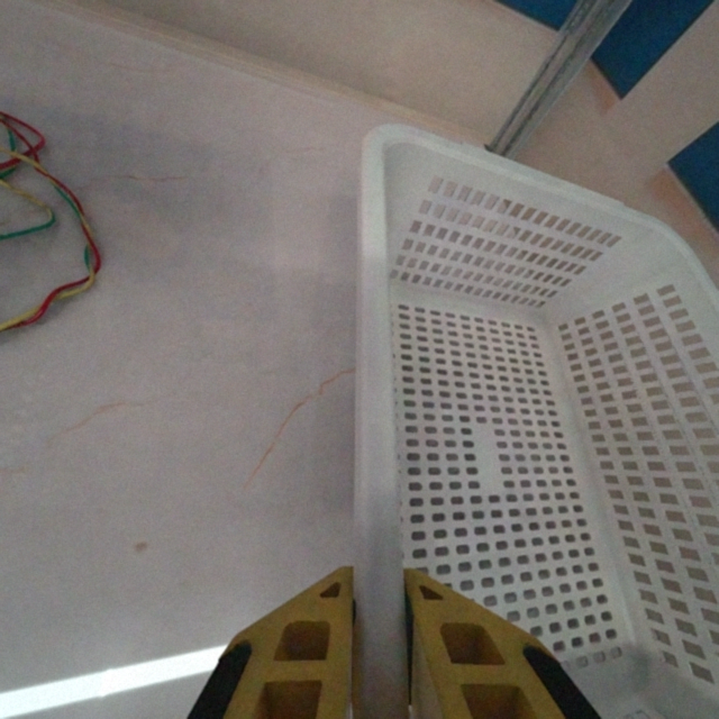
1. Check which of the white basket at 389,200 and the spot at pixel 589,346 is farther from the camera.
spot at pixel 589,346
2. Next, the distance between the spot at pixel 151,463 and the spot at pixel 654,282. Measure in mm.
388
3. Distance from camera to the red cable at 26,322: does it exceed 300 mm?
No.
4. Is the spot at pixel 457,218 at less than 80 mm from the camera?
No.
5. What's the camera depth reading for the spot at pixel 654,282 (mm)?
203
